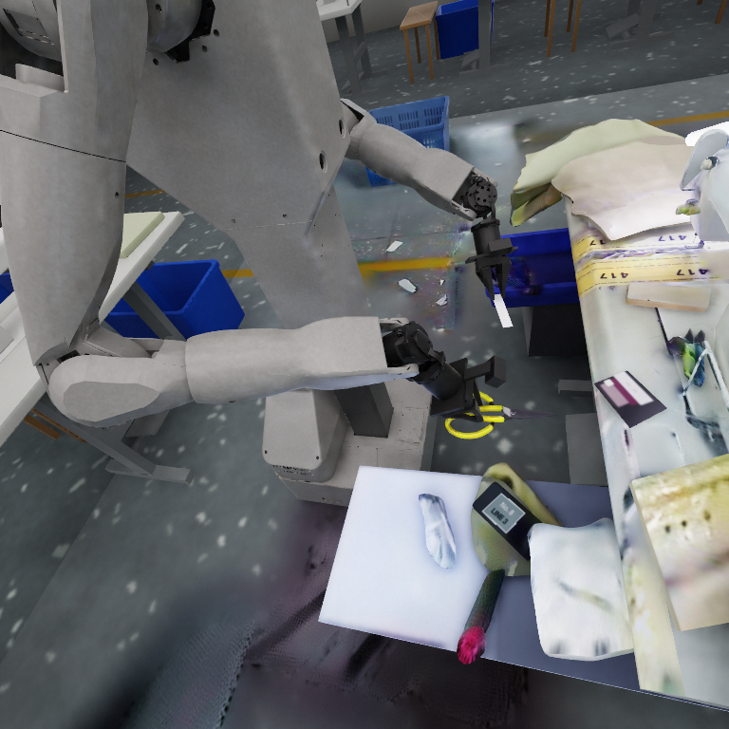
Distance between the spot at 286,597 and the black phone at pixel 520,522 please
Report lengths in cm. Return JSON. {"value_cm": 90}
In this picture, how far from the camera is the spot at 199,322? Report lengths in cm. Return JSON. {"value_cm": 199}
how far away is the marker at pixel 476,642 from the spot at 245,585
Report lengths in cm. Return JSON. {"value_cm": 95}
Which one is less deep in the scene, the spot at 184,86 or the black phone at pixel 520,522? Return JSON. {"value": "spot at 184,86"}
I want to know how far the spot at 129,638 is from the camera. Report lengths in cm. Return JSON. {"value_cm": 138}
